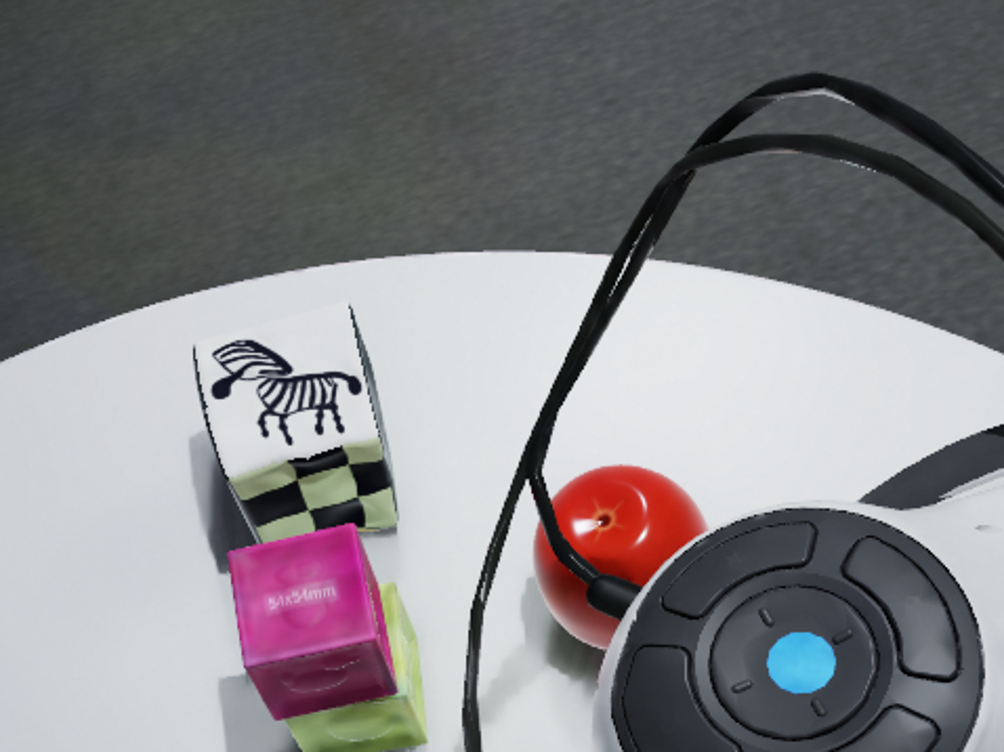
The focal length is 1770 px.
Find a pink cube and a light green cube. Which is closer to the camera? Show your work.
Pink cube: pixel (318, 652), depth ~ 68.0 cm
Light green cube: pixel (395, 725), depth ~ 75.5 cm
Compare the depths: 68.0 < 75.5
Closer to the camera: pink cube
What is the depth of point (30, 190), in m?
2.01
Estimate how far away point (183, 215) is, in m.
1.95
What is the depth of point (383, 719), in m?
0.74
